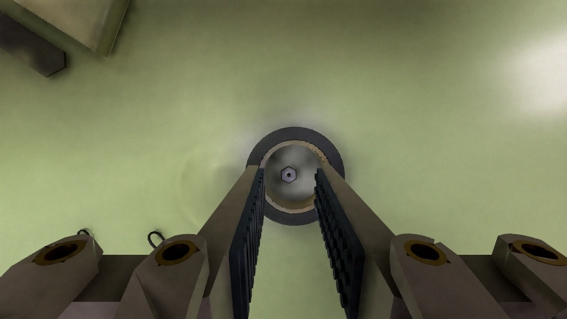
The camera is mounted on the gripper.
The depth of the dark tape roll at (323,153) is 12.7 cm.
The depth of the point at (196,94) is 14.2 cm.
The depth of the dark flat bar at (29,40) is 13.8 cm.
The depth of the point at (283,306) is 15.3 cm.
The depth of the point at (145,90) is 14.2 cm.
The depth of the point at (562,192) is 14.6 cm.
